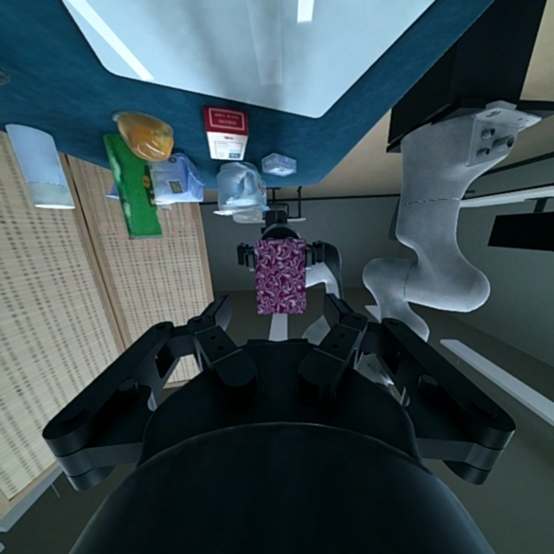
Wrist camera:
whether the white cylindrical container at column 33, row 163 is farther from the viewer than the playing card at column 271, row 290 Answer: Yep.
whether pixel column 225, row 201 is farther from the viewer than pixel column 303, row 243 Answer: Yep.
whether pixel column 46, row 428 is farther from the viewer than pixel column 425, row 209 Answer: Nope.
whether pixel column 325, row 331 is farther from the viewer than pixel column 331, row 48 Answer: Yep.
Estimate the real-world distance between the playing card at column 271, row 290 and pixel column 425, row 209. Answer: 16 inches.
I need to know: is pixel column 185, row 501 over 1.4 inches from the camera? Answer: Nope.
